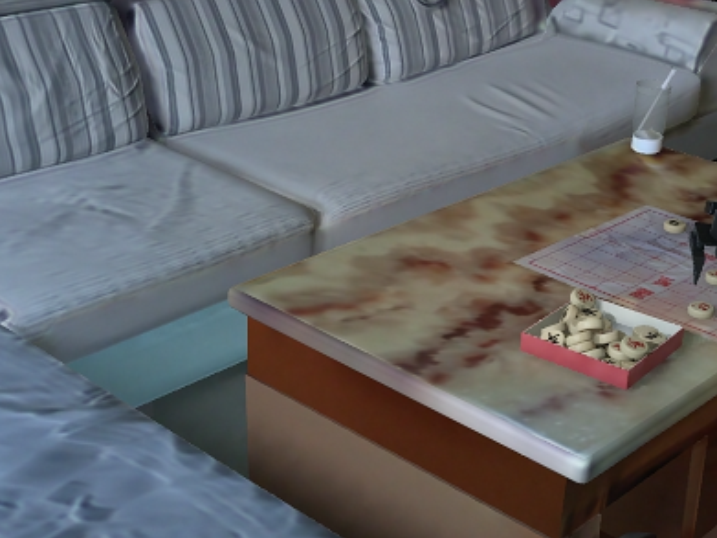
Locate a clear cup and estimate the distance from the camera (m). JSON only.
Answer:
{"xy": [657, 114], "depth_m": 2.977}

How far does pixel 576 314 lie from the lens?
2149mm

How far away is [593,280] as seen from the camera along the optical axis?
2359 mm

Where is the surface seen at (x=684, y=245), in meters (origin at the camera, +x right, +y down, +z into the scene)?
(0.656, -0.048, 2.516)

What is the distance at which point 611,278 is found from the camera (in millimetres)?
2368

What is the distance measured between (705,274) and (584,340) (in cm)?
46.1

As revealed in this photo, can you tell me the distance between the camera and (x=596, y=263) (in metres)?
2.428

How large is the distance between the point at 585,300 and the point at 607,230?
16.56 inches

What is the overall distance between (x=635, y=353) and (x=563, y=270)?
40.6cm

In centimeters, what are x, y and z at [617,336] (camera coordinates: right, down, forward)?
(42.5, 11.1, 206.4)

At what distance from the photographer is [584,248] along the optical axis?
2.491 meters

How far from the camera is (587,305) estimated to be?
2.188 meters

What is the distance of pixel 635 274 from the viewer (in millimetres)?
2385

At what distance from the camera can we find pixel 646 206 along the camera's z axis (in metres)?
2.702

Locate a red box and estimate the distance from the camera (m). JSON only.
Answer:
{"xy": [650, 362], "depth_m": 2.040}
